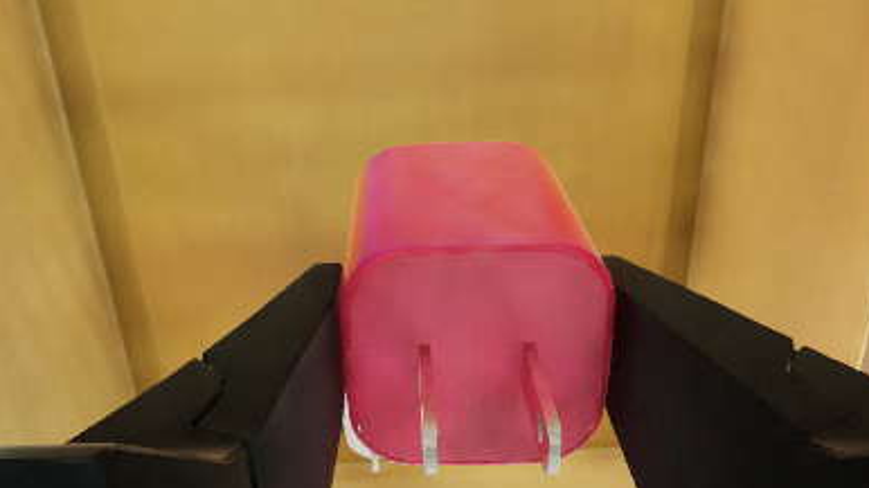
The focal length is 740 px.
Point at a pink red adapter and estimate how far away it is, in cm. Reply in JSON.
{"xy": [453, 266], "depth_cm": 8.6}
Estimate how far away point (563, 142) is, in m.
0.197
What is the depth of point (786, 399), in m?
0.063
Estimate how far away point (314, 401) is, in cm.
8.3
